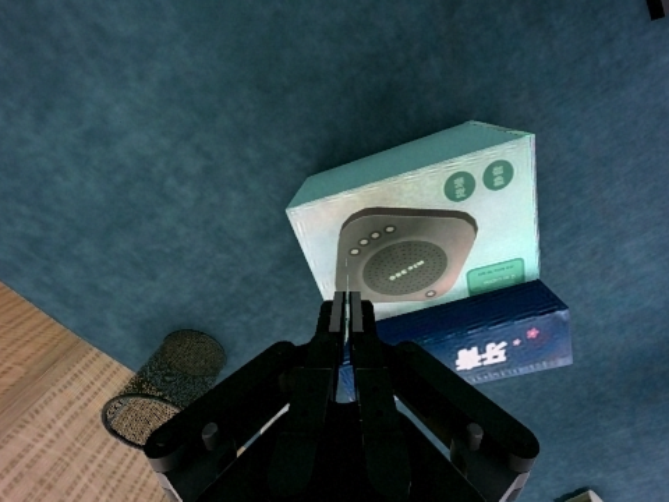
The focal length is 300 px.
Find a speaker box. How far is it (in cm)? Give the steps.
Pixel: (464, 209)
Endpoints: (302, 250), (536, 192)
Span in pixels = sqrt((536 - 302)^2 + (250 - 192)^2) = 241 px
Actual span: about 15.9 cm
Depth = focal length * actual span / span in pixels = 300 * 15.9 / 241 = 19.8 cm
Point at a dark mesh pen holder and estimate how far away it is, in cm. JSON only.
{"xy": [215, 352], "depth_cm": 36.9}
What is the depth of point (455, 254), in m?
0.211
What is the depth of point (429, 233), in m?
0.204
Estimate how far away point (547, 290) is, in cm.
20.6
